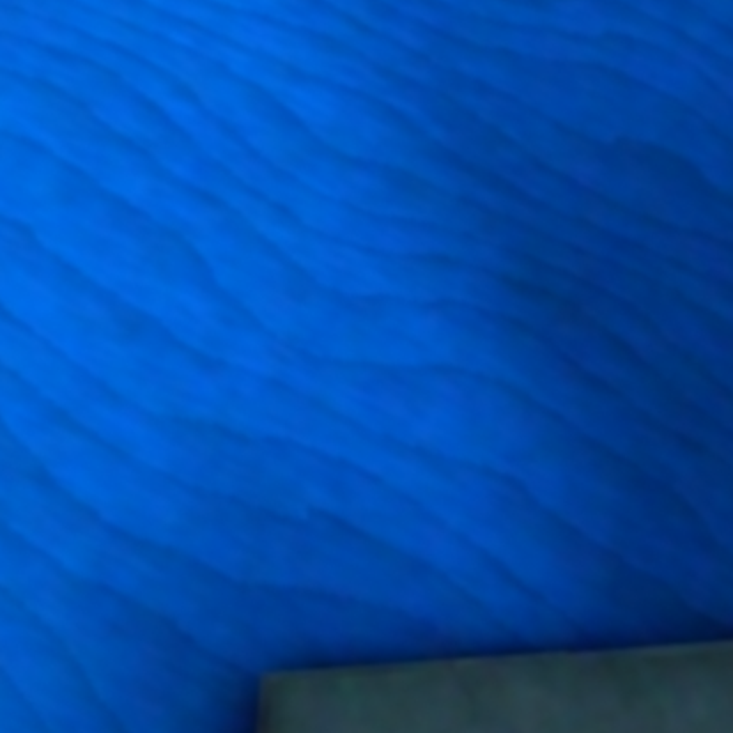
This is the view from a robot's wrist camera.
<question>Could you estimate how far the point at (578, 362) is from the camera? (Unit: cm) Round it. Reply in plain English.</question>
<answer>In camera coordinates, the point at (578, 362) has a depth of 14 centimetres.</answer>
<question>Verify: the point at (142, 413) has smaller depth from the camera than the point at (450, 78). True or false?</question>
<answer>true</answer>
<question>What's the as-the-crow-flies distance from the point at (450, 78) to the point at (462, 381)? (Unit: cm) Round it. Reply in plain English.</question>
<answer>Taking depth into account, the point at (450, 78) and the point at (462, 381) are 4 centimetres apart.</answer>
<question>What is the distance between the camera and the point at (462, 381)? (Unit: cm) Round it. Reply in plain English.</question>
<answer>The photo places the point at (462, 381) at a depth of 14 centimetres.</answer>
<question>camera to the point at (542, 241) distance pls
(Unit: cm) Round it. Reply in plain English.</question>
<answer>The point at (542, 241) lies at roughly 15 centimetres from the camera.</answer>
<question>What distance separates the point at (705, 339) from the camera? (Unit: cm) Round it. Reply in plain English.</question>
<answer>From where the picture was taken, the point at (705, 339) is about 14 centimetres away.</answer>
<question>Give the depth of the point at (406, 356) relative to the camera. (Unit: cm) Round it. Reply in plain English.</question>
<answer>The range from the camera to the point at (406, 356) is 14 centimetres.</answer>
